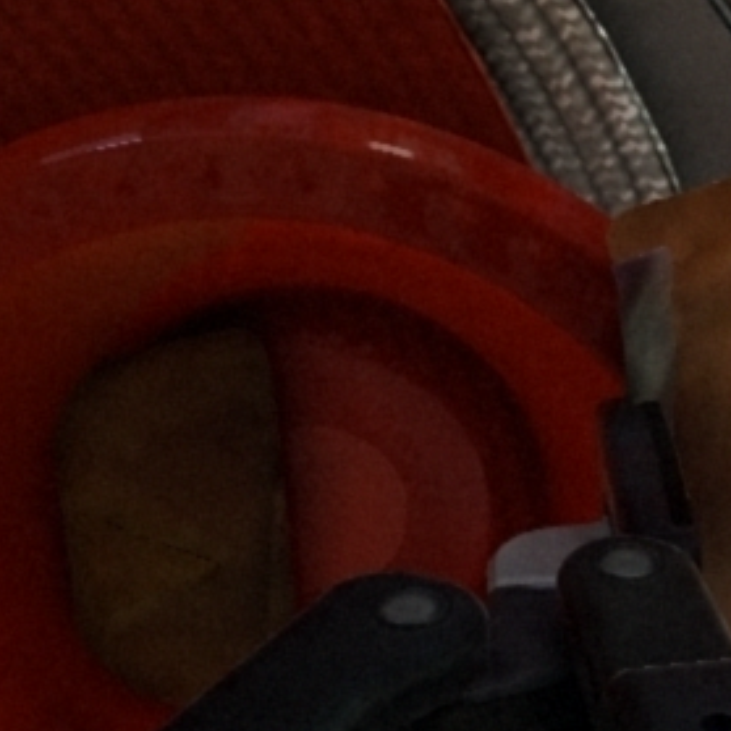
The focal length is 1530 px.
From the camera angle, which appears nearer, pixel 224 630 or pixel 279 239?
pixel 279 239

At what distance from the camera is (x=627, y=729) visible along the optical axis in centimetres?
9.8

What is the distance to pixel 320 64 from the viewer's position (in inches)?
8.88

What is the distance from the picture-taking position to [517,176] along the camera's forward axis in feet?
0.594

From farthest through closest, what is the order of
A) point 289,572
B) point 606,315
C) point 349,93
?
point 289,572 > point 349,93 > point 606,315

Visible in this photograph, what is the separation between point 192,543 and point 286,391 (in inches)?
1.12

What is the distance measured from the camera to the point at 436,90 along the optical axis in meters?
0.225

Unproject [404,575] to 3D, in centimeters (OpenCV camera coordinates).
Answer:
(0.3, 1.7, 12.6)

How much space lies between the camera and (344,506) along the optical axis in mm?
250

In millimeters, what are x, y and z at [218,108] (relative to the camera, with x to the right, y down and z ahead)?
(-17, -31, 183)

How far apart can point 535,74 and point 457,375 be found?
48 mm

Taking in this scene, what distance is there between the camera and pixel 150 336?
0.791 feet

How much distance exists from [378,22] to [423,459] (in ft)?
0.229

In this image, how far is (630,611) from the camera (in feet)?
0.388

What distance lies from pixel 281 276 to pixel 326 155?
0.051m

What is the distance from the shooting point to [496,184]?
0.180 metres

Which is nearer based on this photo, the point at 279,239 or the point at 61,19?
the point at 279,239
